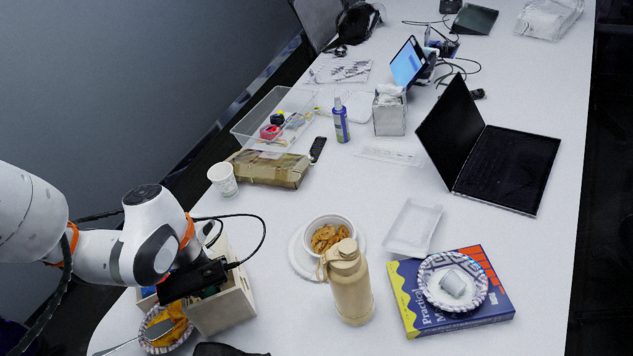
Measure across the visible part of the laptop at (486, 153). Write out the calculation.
Physical span ≈ 39.3 cm
Endpoints: (427, 114), (543, 191)
Span in pixels = √((543 − 427)² + (191 − 114)²) = 139 px
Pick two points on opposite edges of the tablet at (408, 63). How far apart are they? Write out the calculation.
Physical span ≈ 18.1 cm
Endpoints: (395, 56), (432, 76)
Span in pixels = √((432 − 395)² + (76 − 56)²) = 42 px
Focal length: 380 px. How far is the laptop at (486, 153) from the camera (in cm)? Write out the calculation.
Depth = focal length × physical span / span in pixels = 380 × 39.3 / 139 = 107.4 cm
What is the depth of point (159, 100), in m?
2.393
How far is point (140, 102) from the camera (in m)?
2.269
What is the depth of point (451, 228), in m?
1.060
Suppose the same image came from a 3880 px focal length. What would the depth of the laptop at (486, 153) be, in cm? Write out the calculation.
Depth = focal length × physical span / span in pixels = 3880 × 39.3 / 139 = 1097.0 cm
